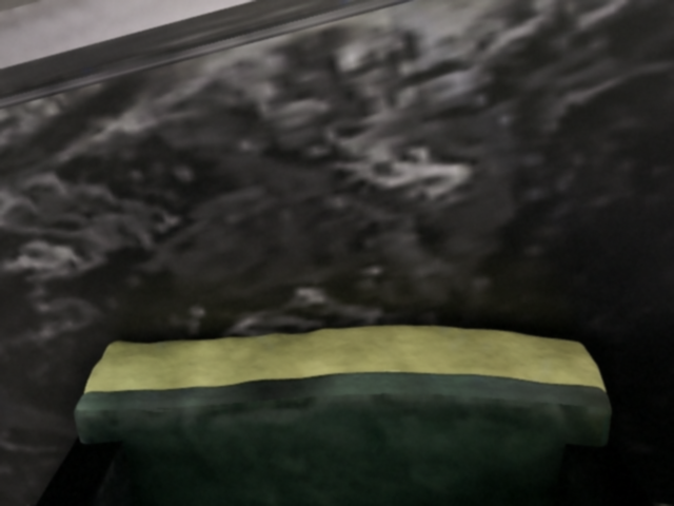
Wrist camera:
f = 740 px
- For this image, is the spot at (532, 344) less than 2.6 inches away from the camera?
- No.
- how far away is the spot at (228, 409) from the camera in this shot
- Roughly 4.1 inches.
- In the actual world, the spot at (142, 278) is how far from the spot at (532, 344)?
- Roughly 2.4 inches.
